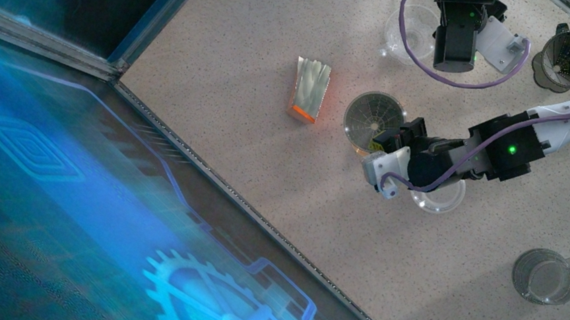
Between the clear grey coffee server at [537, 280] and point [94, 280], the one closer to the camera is point [94, 280].
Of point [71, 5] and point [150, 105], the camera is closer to point [71, 5].
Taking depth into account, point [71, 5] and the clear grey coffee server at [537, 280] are 101.1 cm apart.
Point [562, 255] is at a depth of 104.9 cm.
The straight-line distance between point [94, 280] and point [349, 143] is 70.4 cm.
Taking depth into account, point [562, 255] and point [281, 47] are 69.2 cm apart.
